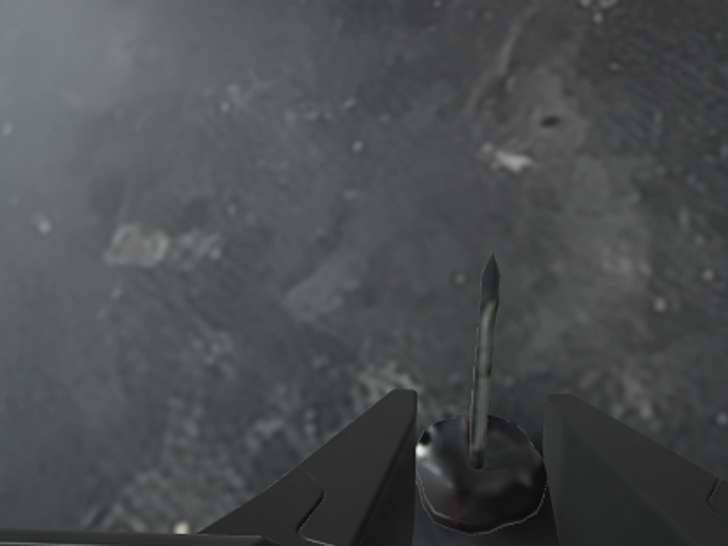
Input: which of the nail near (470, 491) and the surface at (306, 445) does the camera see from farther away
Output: Looking at the nail near (470, 491) and the surface at (306, 445), the one further back is the surface at (306, 445).
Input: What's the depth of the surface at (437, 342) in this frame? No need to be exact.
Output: The depth of the surface at (437, 342) is 16 cm.
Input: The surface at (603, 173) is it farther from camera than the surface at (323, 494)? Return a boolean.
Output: true
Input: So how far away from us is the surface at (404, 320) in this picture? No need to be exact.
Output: The surface at (404, 320) lies at roughly 16 cm from the camera.
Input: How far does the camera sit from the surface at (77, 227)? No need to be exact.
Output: The surface at (77, 227) sits 17 cm from the camera.
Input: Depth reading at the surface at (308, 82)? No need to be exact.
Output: Seen from the camera, the surface at (308, 82) lies at a depth of 17 cm.
